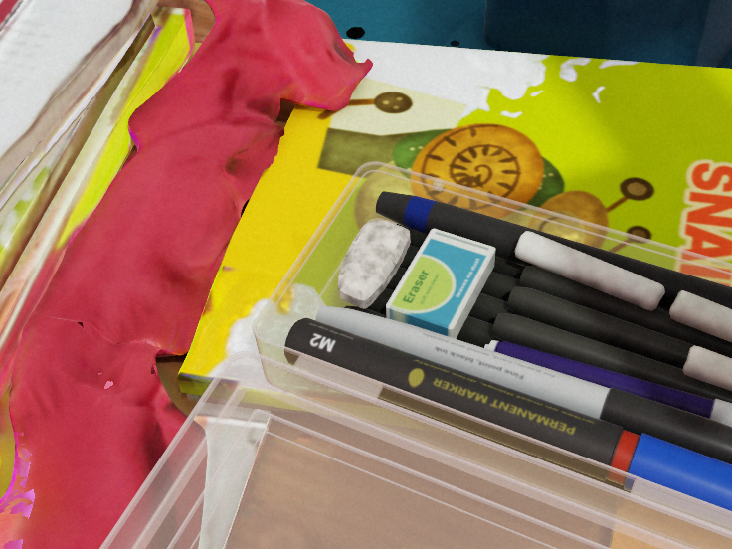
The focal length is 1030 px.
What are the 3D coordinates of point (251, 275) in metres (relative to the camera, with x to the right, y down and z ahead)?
(-0.039, 0.001, 0.349)

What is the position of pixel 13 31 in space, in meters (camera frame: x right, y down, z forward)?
(-0.125, -0.086, 0.363)

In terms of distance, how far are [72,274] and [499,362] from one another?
142 mm

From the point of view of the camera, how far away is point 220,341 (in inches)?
13.03

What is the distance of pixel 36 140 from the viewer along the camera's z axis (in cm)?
33.1

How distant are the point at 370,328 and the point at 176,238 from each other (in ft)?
0.279

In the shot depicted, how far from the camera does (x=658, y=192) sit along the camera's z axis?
368 millimetres

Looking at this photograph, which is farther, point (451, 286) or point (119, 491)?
point (451, 286)

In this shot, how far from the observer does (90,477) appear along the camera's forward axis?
0.940ft

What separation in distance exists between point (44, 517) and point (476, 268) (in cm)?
14.6

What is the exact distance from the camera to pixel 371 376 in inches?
11.50

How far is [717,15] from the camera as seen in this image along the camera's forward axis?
1.997ft

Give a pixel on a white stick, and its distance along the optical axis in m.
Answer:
(726, 326), 0.298 m

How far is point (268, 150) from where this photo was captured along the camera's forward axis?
38.7 centimetres

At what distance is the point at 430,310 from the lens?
1.019 ft

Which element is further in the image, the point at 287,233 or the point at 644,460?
the point at 287,233

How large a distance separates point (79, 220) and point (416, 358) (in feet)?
0.441
